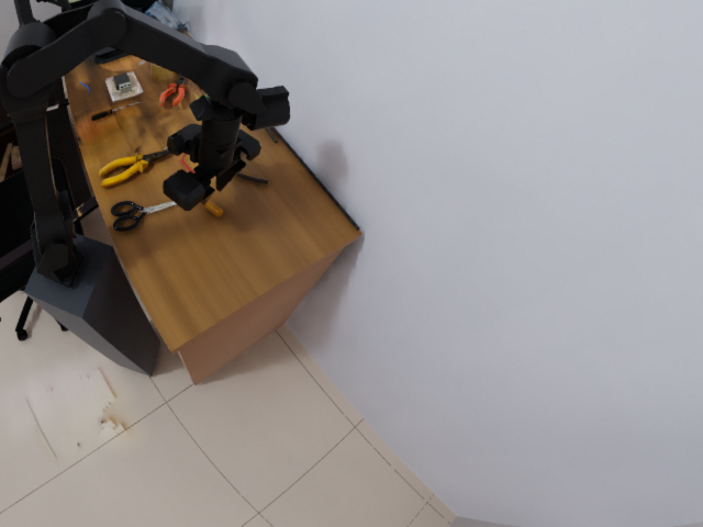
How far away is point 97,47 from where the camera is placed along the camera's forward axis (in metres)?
0.171

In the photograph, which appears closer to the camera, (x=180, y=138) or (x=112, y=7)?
(x=112, y=7)

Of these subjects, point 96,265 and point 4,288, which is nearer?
point 96,265

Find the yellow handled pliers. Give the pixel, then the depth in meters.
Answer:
[142,159], 0.526 meters

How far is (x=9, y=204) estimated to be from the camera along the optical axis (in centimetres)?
54.6

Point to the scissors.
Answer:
(134, 208)

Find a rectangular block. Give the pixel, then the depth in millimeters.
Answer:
(126,88), 582 millimeters

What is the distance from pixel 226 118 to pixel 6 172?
1.423 meters

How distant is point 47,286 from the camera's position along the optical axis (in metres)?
0.365

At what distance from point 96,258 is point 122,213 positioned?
0.097 m

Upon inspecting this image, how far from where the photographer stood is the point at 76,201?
1.006 meters

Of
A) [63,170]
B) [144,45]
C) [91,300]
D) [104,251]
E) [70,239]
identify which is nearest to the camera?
[144,45]

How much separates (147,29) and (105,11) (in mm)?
49

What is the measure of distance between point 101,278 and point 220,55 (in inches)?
16.23

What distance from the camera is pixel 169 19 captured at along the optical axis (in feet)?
2.442

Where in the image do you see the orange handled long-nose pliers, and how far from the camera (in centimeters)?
[181, 81], 67.3 centimeters

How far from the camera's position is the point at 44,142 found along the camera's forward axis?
20.3cm

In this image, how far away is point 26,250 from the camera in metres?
0.430

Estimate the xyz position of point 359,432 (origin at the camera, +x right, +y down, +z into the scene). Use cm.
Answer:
(3.4, 70.4, 120.2)

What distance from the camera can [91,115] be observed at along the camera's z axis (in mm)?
512

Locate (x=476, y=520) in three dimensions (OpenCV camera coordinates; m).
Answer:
(0.568, 1.174, 1.037)
